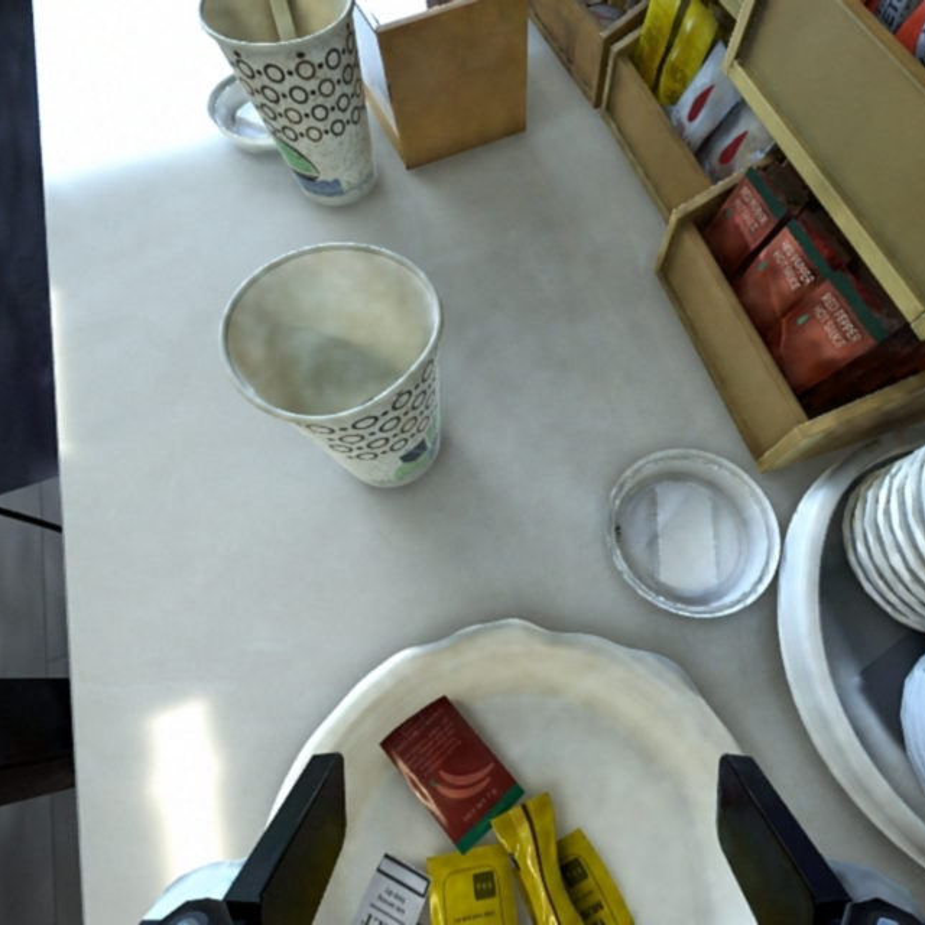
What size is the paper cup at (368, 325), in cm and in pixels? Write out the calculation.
Real size ≈ 8.5 cm
Edge pixels: (297, 430), (412, 263)
Apparent size = √((412 − 297)² + (430 − 263)²) = 203 px
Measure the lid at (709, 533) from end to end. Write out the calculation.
Real size ≈ 9.1 cm
Edge pixels: (607, 533), (778, 533)
Apparent size = 778 − 607 = 171 px
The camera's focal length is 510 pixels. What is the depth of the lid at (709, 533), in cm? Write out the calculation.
Depth = focal length × real size ÷ apparent size = 510 × 9.1 ÷ 171 = 27.1 cm
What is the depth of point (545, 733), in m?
0.248
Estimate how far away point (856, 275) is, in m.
0.257
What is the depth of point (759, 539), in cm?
27.9
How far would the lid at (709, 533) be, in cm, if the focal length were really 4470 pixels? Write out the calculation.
Depth = focal length × real size ÷ apparent size = 4470 × 9.1 ÷ 171 = 237.9 cm
